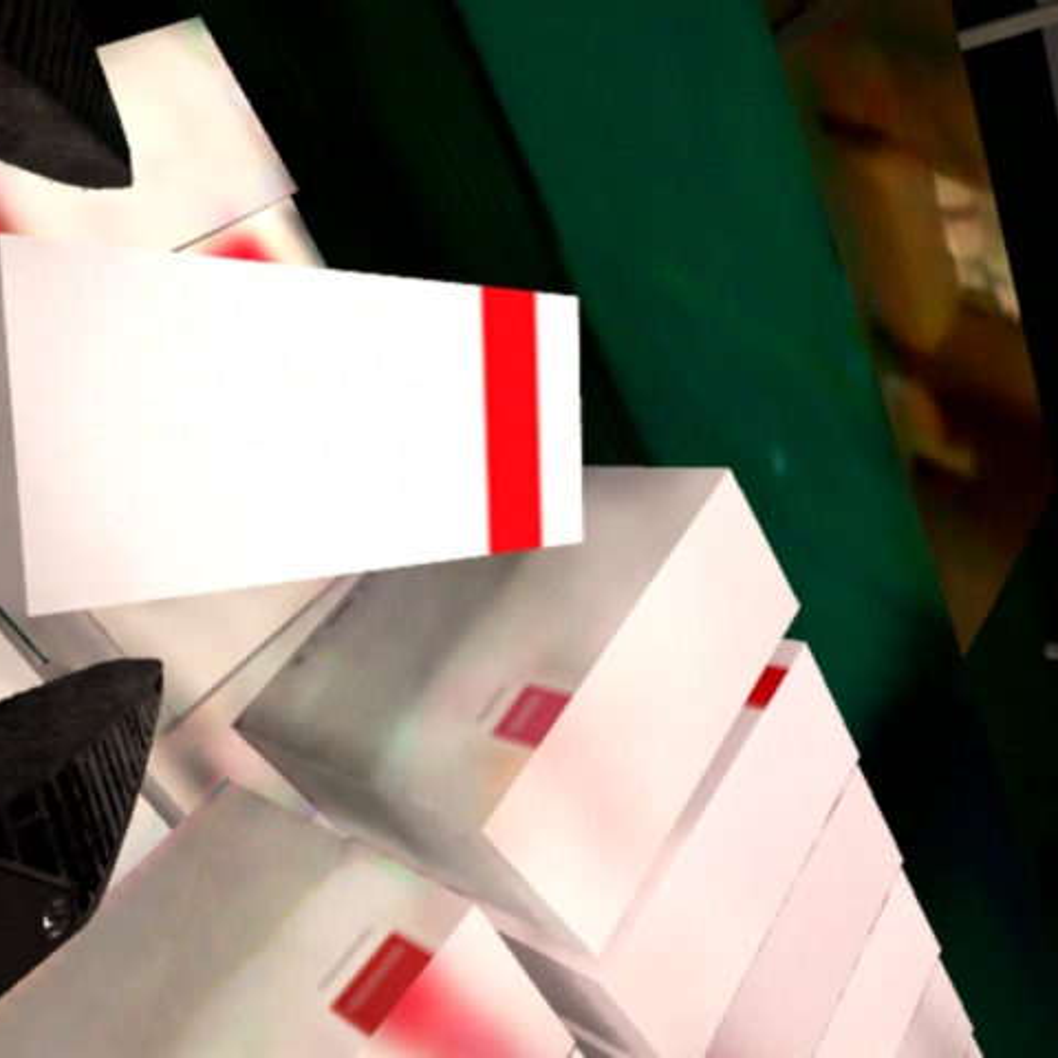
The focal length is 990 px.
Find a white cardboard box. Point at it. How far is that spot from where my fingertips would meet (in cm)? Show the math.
Where the fingertips would meet: pixel (161, 429), depth ≈ 19.6 cm
White cardboard box: pixel (437, 439), depth ≈ 21.9 cm
Forward = object depth - fingertip depth = 21.9 - 19.6 = 2.3 cm
Right of the fingertips ≈ 5.2 cm
Down from the fingertips ≈ 0.0 cm
Distance = √(forward² + right² + down²) = √(2.3² + 5.2² + 0.0²) = 5.7 cm
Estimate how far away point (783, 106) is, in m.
0.99
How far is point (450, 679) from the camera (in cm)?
29.1
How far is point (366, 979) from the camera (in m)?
0.23
